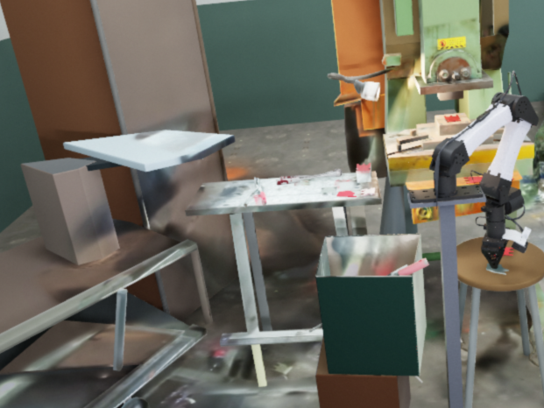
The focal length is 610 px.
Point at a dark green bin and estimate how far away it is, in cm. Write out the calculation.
Location: (351, 329)
Endpoints: (369, 234), (373, 374)
Span in the image = √((373 - 369)² + (374 - 234)²) = 140 px
True span ≈ 42.2 cm
Distance from the camera = focal length × true span / span in the image = 610 × 42.2 / 140 = 183.9 cm
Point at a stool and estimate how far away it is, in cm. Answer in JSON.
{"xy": [469, 272], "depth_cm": 190.6}
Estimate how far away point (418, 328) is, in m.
1.797
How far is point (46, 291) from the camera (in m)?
2.033
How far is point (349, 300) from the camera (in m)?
1.746
